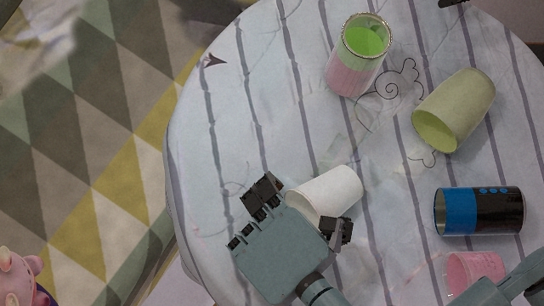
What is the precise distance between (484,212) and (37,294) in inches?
24.64

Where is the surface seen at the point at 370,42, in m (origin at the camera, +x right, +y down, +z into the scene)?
(0.137, -0.154, 2.712)

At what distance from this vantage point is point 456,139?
2.666 metres

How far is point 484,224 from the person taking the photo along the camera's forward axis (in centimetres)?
263.6

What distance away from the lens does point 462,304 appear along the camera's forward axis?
8.015 ft

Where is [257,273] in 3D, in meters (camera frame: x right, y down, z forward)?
(-0.018, 0.155, 2.500)

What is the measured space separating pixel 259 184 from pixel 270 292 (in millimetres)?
161

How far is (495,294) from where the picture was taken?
2.436 meters

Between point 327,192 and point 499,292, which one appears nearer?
point 499,292

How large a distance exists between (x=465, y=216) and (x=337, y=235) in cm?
24.1

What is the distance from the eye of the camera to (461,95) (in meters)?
2.678

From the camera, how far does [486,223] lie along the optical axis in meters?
2.636

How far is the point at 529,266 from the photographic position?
8.017 feet

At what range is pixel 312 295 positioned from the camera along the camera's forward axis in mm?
2459

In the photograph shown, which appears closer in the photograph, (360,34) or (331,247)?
(331,247)

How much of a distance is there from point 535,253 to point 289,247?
313 millimetres
